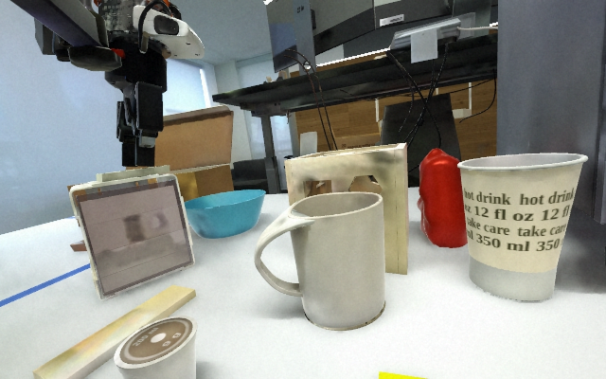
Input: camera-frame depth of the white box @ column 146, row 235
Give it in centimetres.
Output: 32 cm
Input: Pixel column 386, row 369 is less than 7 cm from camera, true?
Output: no
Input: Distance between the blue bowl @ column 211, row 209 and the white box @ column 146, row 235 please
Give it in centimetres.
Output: 13 cm
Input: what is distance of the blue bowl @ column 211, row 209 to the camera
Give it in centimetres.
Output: 45 cm
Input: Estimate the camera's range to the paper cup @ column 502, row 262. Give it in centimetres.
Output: 22 cm
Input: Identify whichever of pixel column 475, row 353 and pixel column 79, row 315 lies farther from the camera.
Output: pixel column 79, row 315
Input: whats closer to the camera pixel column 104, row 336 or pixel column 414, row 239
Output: pixel column 104, row 336
